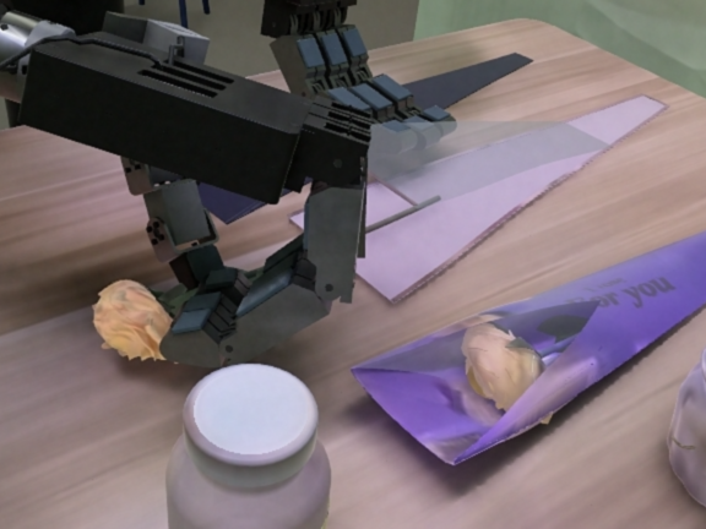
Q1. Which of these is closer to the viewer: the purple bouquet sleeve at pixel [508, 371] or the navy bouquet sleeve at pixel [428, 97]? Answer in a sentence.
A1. The purple bouquet sleeve is closer to the camera.

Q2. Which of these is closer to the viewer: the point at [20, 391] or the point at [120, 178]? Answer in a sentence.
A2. The point at [20, 391] is closer to the camera.

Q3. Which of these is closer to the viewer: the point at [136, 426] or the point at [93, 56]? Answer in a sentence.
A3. The point at [93, 56] is closer to the camera.

